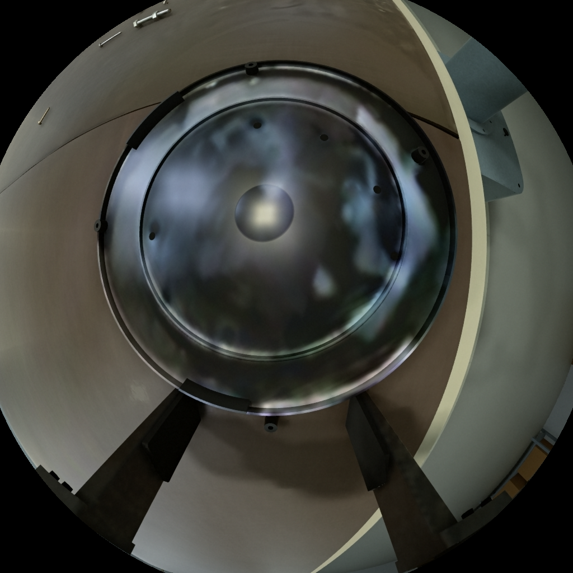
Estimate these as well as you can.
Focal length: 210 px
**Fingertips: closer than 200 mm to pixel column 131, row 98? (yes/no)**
no

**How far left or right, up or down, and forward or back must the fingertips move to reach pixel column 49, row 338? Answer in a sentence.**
The end effector reaches pixel column 49, row 338 with its fingertips after moving 217 mm left, 18 mm up and 5 mm forward.

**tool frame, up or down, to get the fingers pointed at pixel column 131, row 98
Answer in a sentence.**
For pointing at pixel column 131, row 98, the required vertical shift in the gripper's frame is up.

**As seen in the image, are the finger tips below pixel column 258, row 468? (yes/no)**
No.

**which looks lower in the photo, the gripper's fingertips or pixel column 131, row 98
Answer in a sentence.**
In the photo, the gripper's fingertips appear lower than pixel column 131, row 98.

